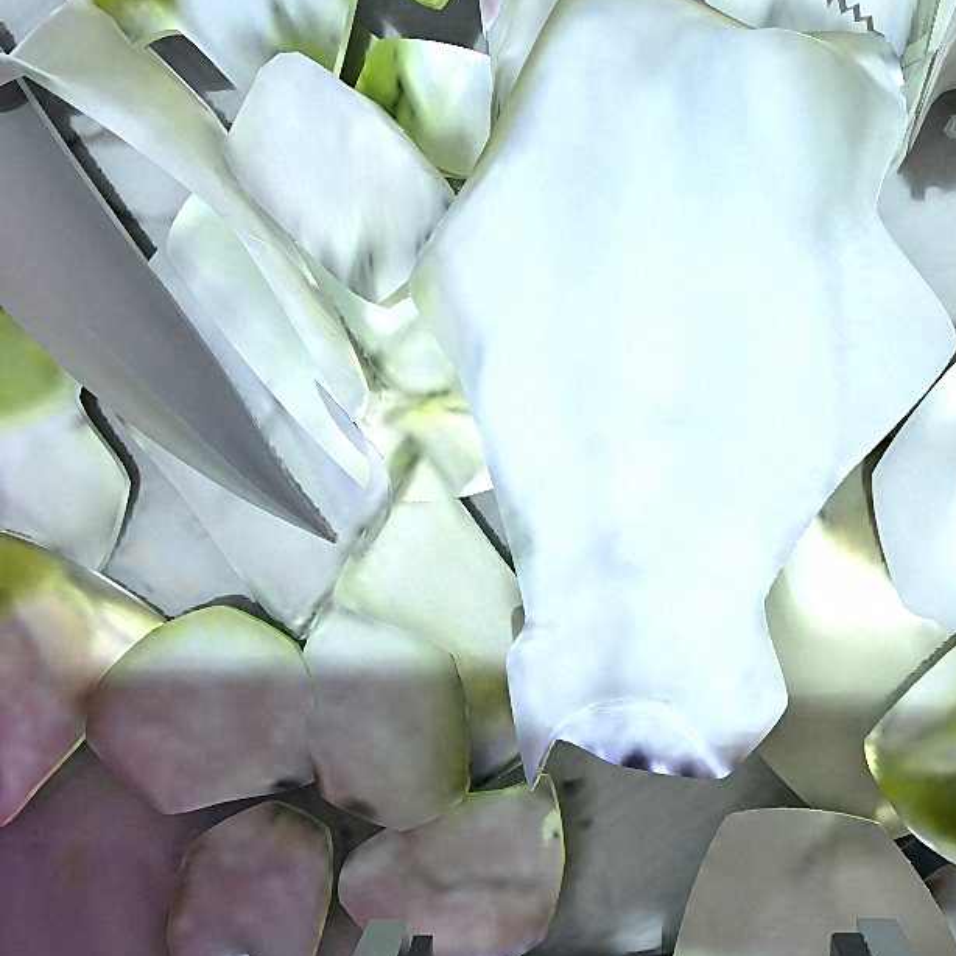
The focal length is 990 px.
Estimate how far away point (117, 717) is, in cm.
17.8
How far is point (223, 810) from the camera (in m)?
0.20
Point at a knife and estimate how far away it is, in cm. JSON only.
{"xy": [114, 321], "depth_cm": 16.1}
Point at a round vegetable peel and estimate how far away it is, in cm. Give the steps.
Position in the image: (193, 718)
Edge pixels: (85, 733), (314, 685)
Size in pixels = √((314 - 85)² + (733 - 685)²) = 234 px
Actual size ≈ 4.1 cm
Distance = focal length × actual size / size in pixels = 990 × 4.1 / 234 = 17.3 cm
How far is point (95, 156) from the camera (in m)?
0.17
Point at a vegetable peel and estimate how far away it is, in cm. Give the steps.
Position in the image: (235, 913)
Edge pixels: (171, 901), (319, 943)
Size in pixels = √((319 - 171)² + (943 - 901)²) = 154 px
Actual size ≈ 3.1 cm
Distance = focal length × actual size / size in pixels = 990 × 3.1 / 154 = 19.9 cm
